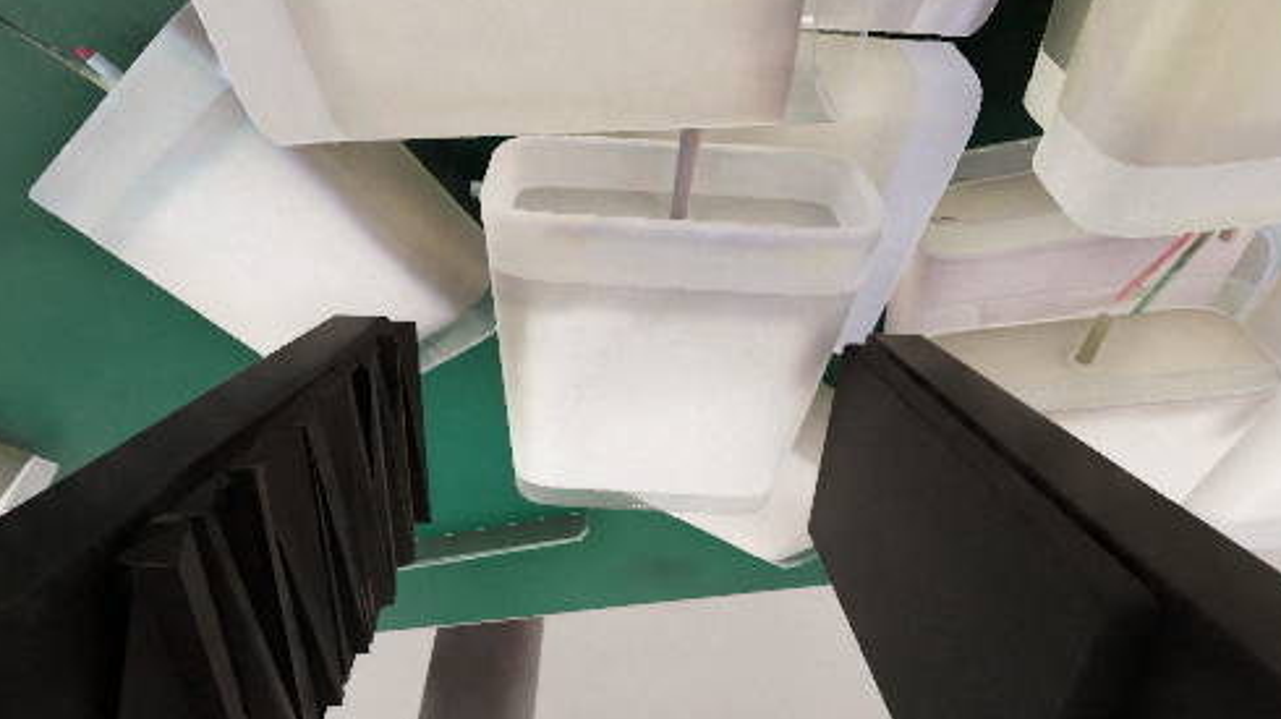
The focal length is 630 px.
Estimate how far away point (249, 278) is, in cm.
9.0
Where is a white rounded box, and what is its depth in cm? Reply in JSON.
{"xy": [654, 265], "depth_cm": 6.4}
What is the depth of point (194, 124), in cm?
7.3
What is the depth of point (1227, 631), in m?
0.031
